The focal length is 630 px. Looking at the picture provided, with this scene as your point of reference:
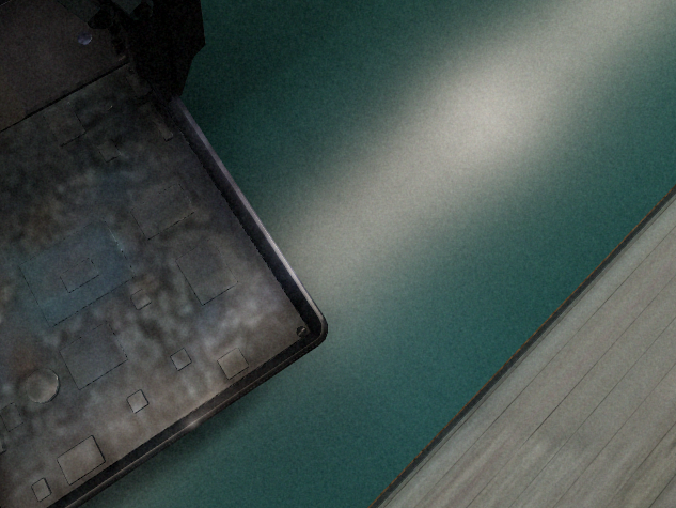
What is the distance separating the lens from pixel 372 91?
325mm

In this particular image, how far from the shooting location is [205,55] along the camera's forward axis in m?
0.310

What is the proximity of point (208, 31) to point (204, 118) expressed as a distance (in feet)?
0.166

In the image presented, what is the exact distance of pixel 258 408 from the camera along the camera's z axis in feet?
0.918

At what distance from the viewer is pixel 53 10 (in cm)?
24.4

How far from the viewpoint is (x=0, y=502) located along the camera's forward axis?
8.22 inches

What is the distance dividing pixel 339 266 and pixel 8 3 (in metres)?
0.190

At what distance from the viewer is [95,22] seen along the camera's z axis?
168mm

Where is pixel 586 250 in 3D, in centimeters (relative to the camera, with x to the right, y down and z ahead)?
(11.4, -0.5, 32.9)

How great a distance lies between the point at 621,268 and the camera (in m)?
0.324

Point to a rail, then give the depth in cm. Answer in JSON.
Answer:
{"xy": [622, 410], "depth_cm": 30.9}

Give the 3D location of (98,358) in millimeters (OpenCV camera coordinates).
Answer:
(-86, 37, 222)

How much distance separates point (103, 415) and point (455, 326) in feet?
0.527

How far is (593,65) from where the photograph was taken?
35.5 centimetres

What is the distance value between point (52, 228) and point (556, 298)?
0.228 meters
